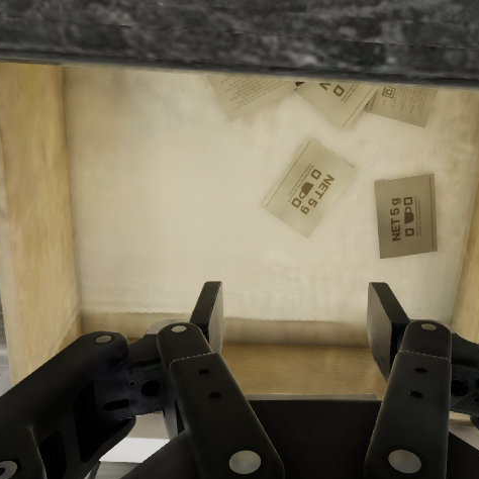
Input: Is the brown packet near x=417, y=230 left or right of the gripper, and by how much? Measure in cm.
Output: Right: 10.3 cm
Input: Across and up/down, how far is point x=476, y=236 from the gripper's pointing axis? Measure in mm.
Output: Right: 145 mm; down: 16 mm
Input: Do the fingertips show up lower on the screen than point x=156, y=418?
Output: No
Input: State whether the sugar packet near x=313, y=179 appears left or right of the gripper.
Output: Right
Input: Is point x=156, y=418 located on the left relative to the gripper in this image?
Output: Yes
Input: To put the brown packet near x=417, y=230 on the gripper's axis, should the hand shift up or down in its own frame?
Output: Down
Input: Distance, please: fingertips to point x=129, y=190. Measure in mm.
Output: 209 mm
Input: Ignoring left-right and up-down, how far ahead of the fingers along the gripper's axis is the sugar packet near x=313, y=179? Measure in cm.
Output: 17.0 cm
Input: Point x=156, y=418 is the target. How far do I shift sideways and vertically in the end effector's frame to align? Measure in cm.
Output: Left: 8.7 cm; down: 12.2 cm
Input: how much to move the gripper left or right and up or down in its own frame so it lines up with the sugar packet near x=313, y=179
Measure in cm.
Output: Right: 2.1 cm; up: 2.7 cm
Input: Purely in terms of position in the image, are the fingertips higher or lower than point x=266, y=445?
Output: Higher
